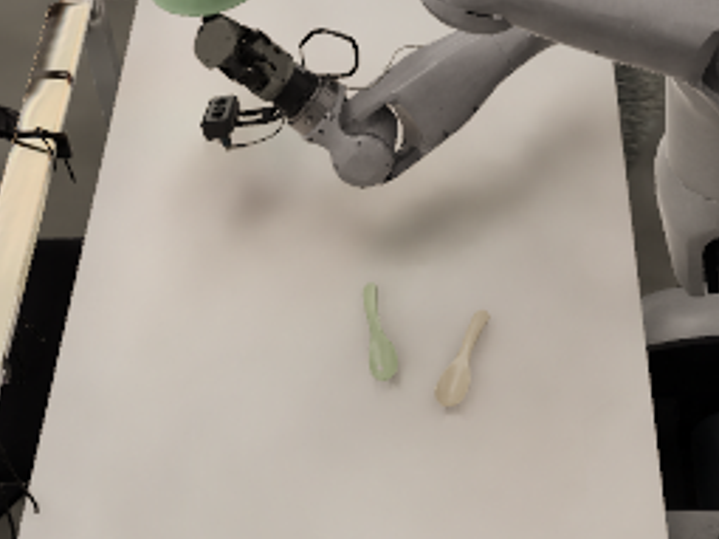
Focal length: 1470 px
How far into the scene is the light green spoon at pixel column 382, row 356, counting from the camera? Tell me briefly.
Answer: The light green spoon at pixel column 382, row 356 sits about 1.82 m away.
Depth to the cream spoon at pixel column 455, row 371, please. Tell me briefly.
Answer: It's about 1.79 m away.
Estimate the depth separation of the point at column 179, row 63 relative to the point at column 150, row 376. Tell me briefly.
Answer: Approximately 0.38 m.
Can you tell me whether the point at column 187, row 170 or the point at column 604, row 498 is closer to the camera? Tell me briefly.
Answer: Should be the point at column 604, row 498.
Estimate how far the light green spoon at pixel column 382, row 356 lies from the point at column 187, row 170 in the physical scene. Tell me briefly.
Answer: Around 0.43 m.
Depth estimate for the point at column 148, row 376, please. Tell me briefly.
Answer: The camera is 1.82 m from the point at column 148, row 376.
